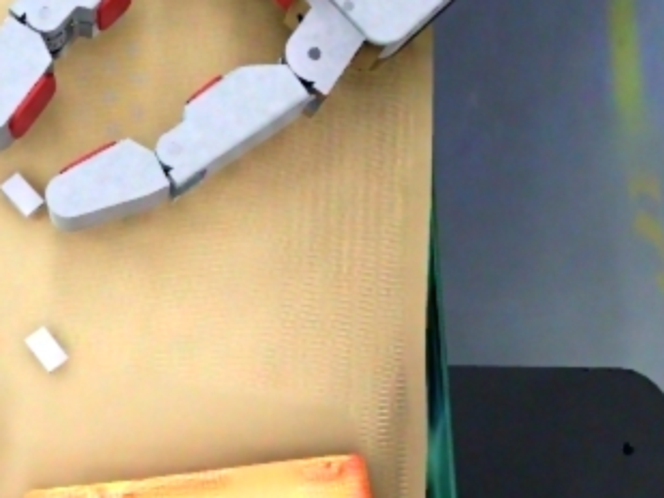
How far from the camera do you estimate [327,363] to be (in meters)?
0.52

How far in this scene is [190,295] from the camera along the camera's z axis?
0.51 m

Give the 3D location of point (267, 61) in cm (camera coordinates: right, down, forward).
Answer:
(-3.2, -9.4, 54.5)

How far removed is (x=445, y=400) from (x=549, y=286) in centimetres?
89.3

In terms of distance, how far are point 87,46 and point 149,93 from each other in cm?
3.8

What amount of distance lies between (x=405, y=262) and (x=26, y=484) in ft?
0.68

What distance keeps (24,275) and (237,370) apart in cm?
10.7

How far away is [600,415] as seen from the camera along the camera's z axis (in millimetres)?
1106

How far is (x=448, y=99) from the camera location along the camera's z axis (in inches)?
55.89

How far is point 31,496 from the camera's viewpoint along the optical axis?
45.0 cm

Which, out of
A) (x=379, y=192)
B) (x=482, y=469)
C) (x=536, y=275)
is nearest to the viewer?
(x=379, y=192)

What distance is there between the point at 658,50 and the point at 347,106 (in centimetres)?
108.0

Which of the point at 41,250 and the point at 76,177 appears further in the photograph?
the point at 41,250

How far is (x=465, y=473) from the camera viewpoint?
1058 millimetres

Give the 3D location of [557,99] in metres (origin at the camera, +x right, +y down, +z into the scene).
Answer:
(0.299, -0.199, 1.460)

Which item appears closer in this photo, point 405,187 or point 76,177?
point 76,177

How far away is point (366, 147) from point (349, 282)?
7.0cm

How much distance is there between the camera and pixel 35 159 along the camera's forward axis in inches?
19.88

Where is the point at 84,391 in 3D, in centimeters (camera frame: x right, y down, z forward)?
(-11.2, 6.5, 48.9)

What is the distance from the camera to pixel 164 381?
49.9 cm

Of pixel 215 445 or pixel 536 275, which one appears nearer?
pixel 215 445

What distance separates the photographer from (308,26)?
487 mm

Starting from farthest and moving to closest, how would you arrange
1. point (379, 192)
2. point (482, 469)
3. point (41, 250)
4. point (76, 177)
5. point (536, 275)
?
point (536, 275) → point (482, 469) → point (379, 192) → point (41, 250) → point (76, 177)
